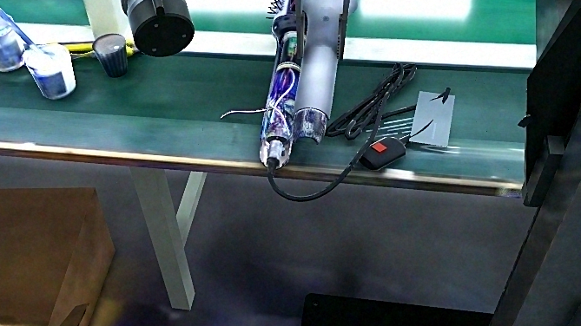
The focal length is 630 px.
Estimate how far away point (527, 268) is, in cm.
38.2
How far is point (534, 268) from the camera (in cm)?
36.7
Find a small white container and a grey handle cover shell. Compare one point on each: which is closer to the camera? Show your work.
Small white container: pixel (51, 66), depth ≈ 84.0 cm
Grey handle cover shell: pixel (316, 92), depth ≈ 71.6 cm
Comparison: 71.6 < 84.0
Closer: grey handle cover shell
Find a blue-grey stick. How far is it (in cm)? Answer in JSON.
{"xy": [23, 35], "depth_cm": 84.2}
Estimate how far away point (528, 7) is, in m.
0.945
